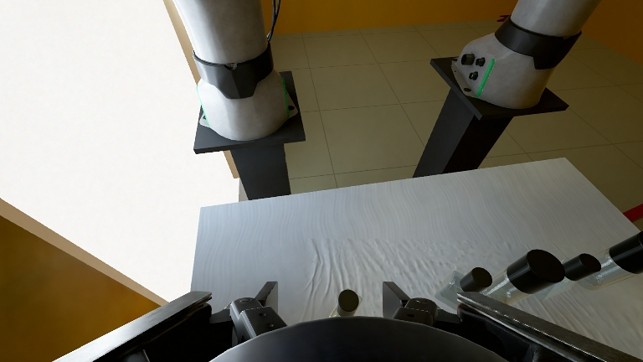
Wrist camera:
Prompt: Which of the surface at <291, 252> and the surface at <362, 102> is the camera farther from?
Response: surface at <362, 102>

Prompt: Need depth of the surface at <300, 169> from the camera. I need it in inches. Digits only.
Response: 60.4

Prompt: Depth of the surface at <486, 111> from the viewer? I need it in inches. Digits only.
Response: 20.6

